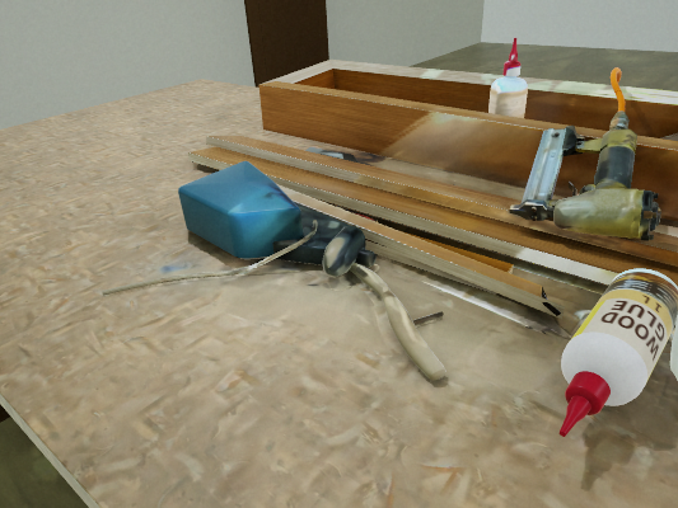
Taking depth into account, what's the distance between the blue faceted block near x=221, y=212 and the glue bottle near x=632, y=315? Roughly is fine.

About 55 centimetres.

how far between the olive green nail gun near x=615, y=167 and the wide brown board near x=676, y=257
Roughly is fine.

About 16 centimetres.

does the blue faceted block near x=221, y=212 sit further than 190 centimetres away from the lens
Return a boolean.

False

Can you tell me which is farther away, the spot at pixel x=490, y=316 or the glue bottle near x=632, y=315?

The spot at pixel x=490, y=316.

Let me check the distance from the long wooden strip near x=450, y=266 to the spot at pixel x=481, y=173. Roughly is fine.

About 39 centimetres.

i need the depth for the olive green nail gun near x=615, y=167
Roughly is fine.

About 76 centimetres.

